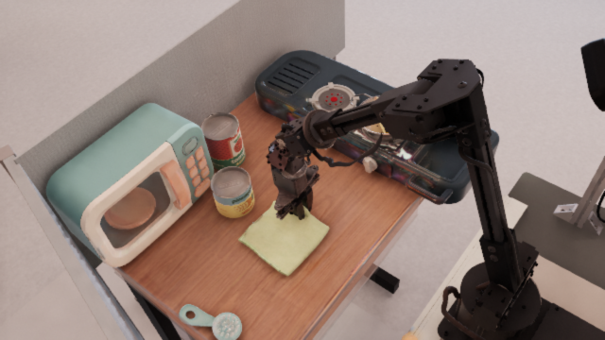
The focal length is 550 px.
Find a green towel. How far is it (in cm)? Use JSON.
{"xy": [275, 245], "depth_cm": 85.8}
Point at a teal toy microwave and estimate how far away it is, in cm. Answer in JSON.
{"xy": [157, 160], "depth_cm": 80.3}
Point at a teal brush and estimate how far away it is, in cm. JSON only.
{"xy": [226, 323], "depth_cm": 77.1}
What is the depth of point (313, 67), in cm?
107.5
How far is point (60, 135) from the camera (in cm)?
78.7
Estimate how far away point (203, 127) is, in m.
0.939
